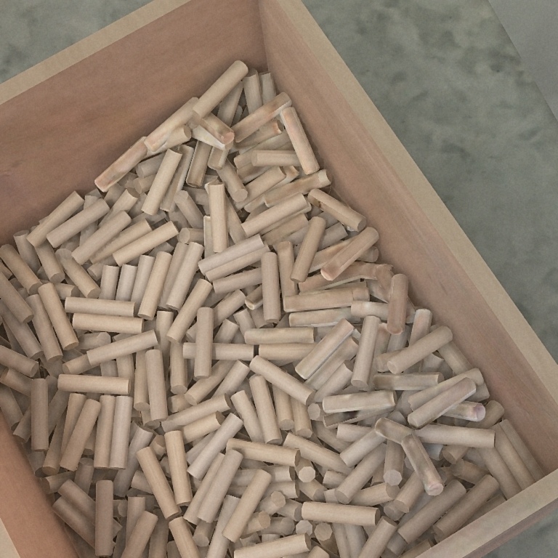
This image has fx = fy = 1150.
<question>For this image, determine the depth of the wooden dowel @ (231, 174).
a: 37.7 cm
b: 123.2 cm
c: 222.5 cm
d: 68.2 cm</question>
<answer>d</answer>
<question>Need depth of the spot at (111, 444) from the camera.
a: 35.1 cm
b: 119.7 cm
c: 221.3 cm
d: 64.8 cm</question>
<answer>d</answer>
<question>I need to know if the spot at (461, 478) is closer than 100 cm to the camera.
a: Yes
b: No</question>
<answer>a</answer>
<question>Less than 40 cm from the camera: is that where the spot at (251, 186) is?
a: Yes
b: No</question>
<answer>b</answer>
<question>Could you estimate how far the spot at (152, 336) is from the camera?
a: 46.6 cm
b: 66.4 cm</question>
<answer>b</answer>
